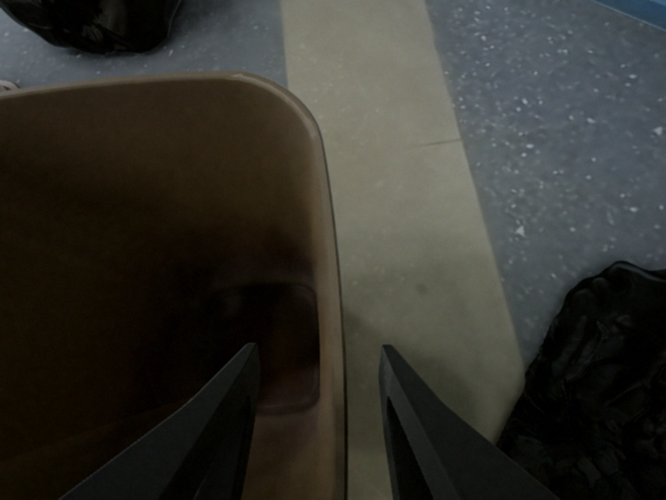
The distance from the camera to the spot at pixel (472, 220) minus the distance to the spot at pixel (65, 361) comes out to 16.9cm.
When the spot at pixel (610, 305) and the spot at pixel (80, 417) are compared by camera distance, the farther is the spot at pixel (610, 305).
The spot at pixel (498, 301) lies at roughly 35.6cm from the camera.
Depth comparison of the spot at pixel (0, 312) and the spot at pixel (487, 246): the farther is the spot at pixel (487, 246).
The vector from the spot at pixel (610, 305) to the spot at pixel (80, 417) has a length of 41.5cm.
